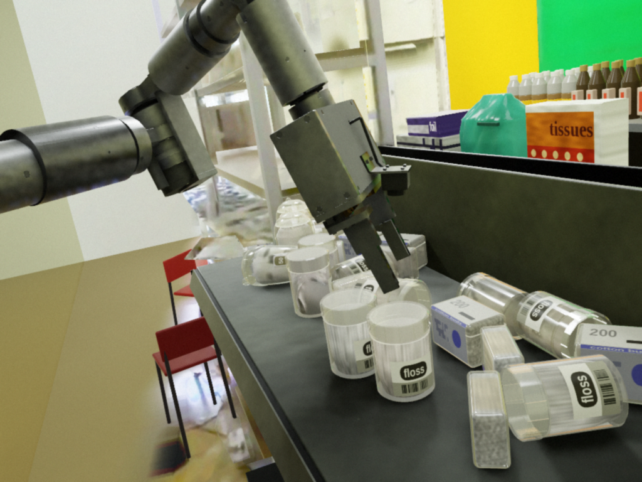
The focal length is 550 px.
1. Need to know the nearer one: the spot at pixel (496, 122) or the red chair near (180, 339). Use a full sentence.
Comparing the spot at pixel (496, 122) with the red chair near (180, 339), the nearer to the camera is the spot at pixel (496, 122).
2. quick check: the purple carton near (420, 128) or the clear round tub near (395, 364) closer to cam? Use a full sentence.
Of the two, the purple carton near (420, 128) and the clear round tub near (395, 364), the one nearest the camera is the clear round tub.
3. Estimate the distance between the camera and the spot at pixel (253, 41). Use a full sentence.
Looking through the camera, the spot at pixel (253, 41) is about 0.485m away.
